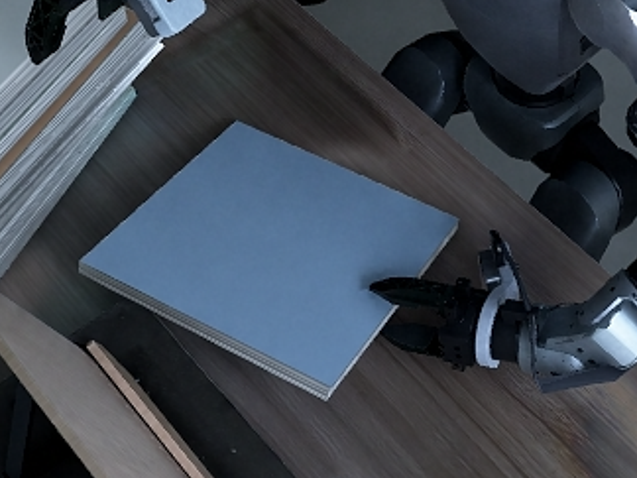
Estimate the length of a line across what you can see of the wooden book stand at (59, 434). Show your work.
Actual size ≈ 12.8 cm
Edges: (5, 477), (135, 375)
Size in pixels = √((135 - 5)² + (477 - 375)²) = 165 px
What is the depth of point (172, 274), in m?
1.086
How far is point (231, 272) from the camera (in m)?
1.098
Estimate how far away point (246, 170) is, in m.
1.210
